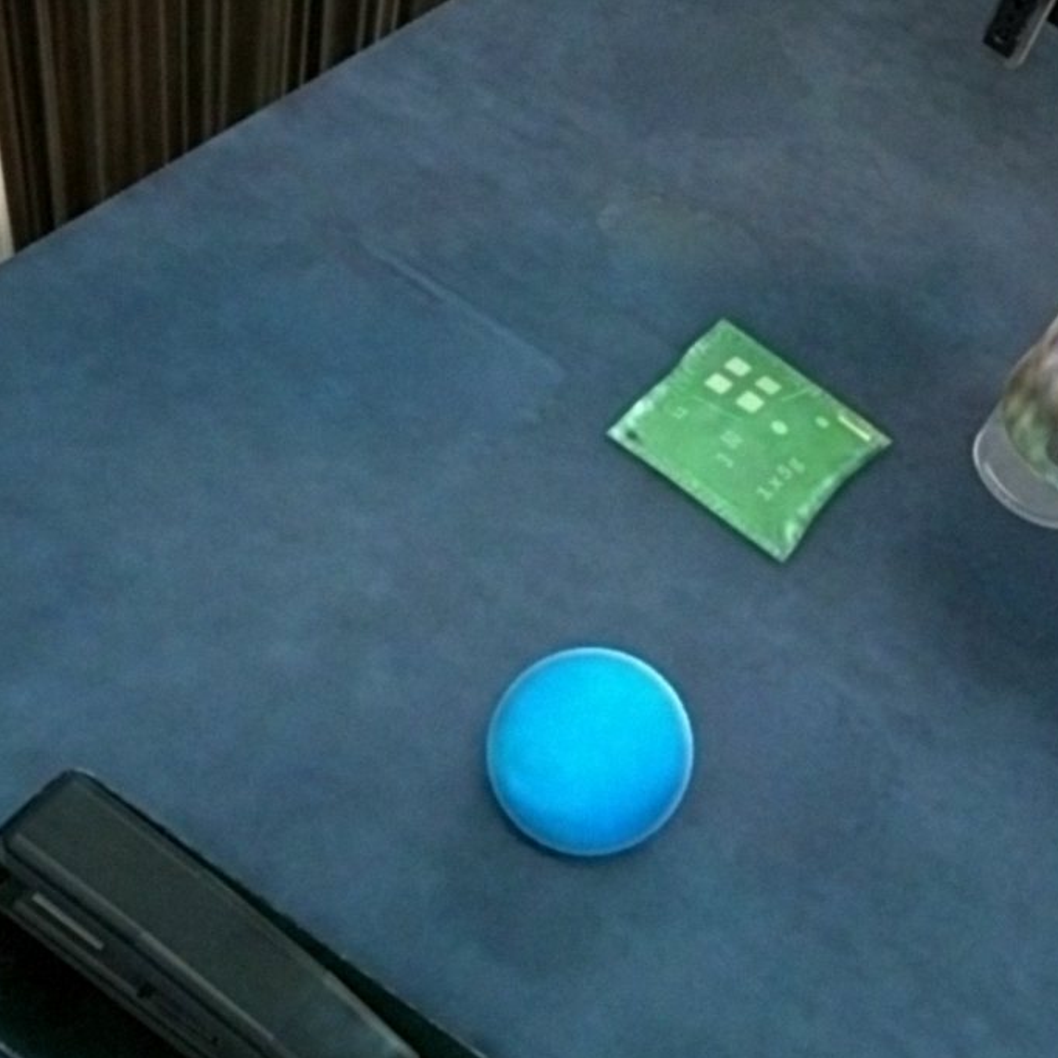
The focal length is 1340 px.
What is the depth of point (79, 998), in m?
0.355
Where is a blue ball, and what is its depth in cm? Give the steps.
Position in the image: (587, 734)
Opposite edges: (589, 648), (589, 854)
Span in the image = 854 - 648 = 206 px
Actual span ≈ 6.2 cm
Depth = focal length × actual span / span in the image = 1340 × 6.2 / 206 = 40.3 cm
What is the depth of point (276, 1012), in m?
0.315
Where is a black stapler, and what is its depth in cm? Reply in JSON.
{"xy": [205, 943], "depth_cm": 31.5}
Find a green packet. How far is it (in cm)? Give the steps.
Position in the image: (757, 473)
Opposite edges: (667, 376), (829, 496)
Span in the image = √((829 - 667)² + (496 - 376)²) = 202 px
Actual span ≈ 8.5 cm
Depth = focal length × actual span / span in the image = 1340 × 8.5 / 202 = 56.4 cm
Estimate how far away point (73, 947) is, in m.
0.345
